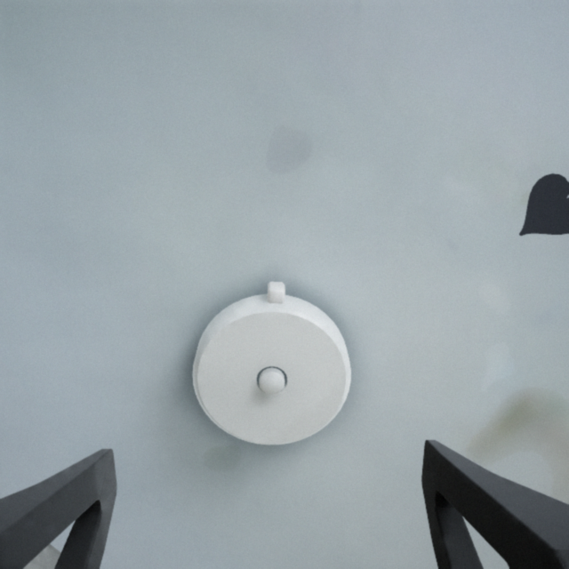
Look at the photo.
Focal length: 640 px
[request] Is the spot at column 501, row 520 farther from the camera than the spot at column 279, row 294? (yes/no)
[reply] No.
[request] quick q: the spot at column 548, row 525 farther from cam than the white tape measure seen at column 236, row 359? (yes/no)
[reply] No.
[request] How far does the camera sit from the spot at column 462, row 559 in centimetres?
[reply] 15.0
